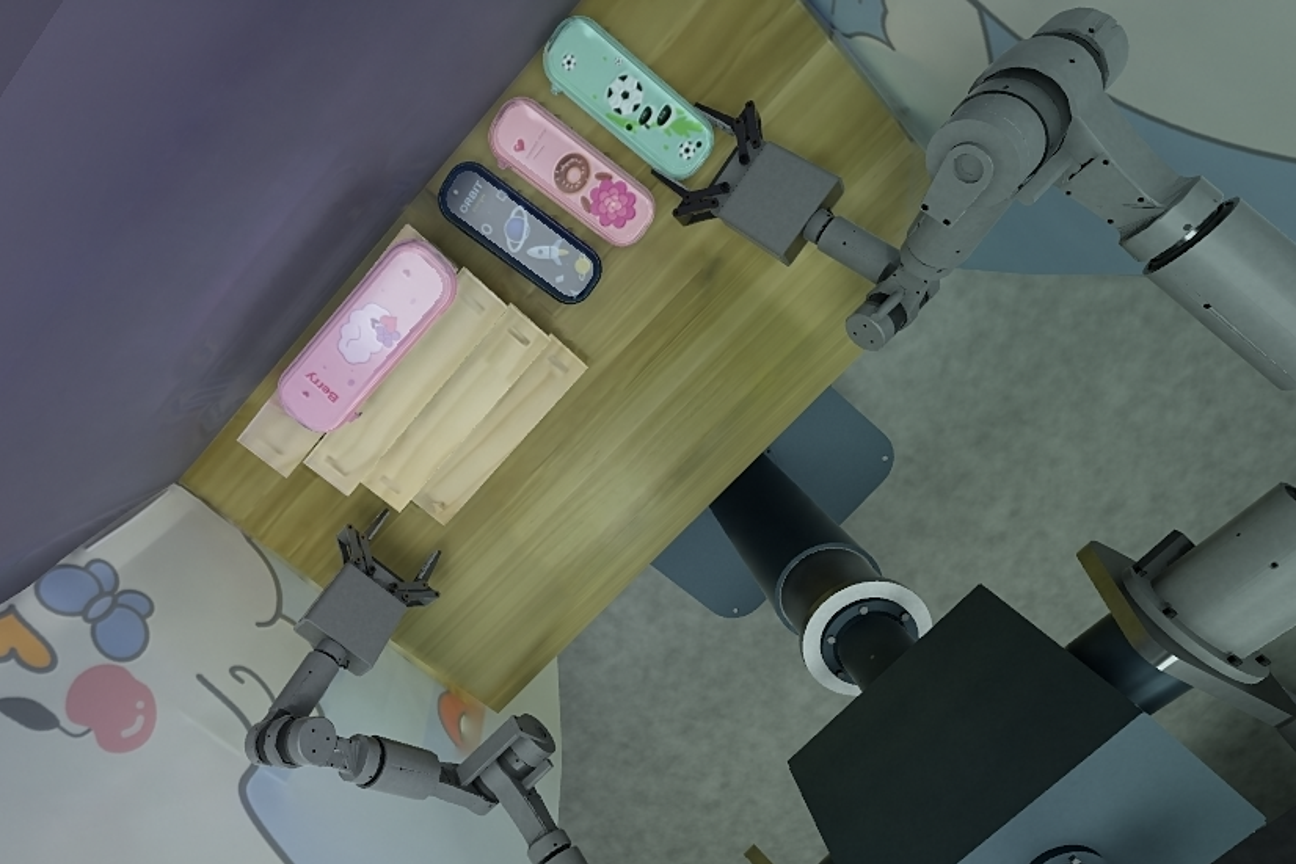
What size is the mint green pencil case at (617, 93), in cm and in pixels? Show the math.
Actual size ≈ 21.8 cm
Edges: (550, 38), (702, 164)
Size in the image = √((702 − 550)² + (164 − 38)²) = 197 px
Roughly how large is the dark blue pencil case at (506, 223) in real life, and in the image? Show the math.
Actual size ≈ 21.8 cm
Edges: (445, 178), (592, 288)
Size in the image = √((592 − 445)² + (288 − 178)²) = 184 px
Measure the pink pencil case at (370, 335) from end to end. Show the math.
Actual size ≈ 21.7 cm
Edges: (298, 422), (440, 254)
Size in the image = √((440 − 298)² + (422 − 254)²) = 220 px
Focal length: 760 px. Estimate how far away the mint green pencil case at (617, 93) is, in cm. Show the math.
Distance = focal length × actual size ÷ size in the image = 760 × 21.8 ÷ 197 = 84.1 cm
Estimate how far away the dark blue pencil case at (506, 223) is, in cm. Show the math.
Distance = focal length × actual size ÷ size in the image = 760 × 21.8 ÷ 184 = 90.0 cm
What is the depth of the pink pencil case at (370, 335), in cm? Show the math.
Distance = focal length × actual size ÷ size in the image = 760 × 21.7 ÷ 220 = 75.0 cm
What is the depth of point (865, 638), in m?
0.89
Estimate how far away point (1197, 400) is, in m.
1.83
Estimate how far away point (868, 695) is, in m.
0.78
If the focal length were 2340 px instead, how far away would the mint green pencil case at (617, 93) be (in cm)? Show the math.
Distance = focal length × actual size ÷ size in the image = 2340 × 21.8 ÷ 197 = 258.9 cm
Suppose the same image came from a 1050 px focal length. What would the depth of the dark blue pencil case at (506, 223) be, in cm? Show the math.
Distance = focal length × actual size ÷ size in the image = 1050 × 21.8 ÷ 184 = 124.4 cm
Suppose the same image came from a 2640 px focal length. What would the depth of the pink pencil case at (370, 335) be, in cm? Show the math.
Distance = focal length × actual size ÷ size in the image = 2640 × 21.7 ÷ 220 = 260.4 cm
